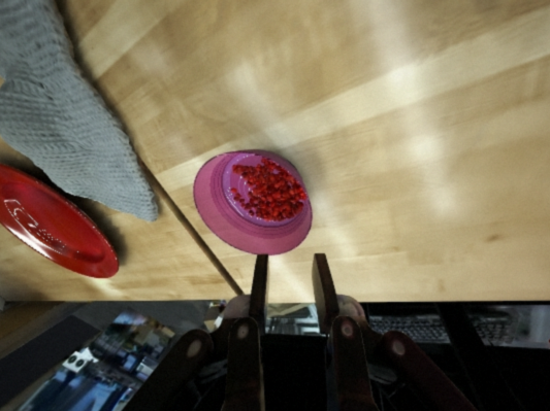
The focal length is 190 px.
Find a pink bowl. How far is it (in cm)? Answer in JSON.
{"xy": [269, 238], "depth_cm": 23.0}
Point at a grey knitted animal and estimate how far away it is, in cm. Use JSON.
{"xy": [73, 122], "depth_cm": 21.1}
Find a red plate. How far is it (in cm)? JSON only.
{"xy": [55, 224], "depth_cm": 36.3}
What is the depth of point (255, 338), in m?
0.076
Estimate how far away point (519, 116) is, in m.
0.138
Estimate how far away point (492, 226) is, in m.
0.186
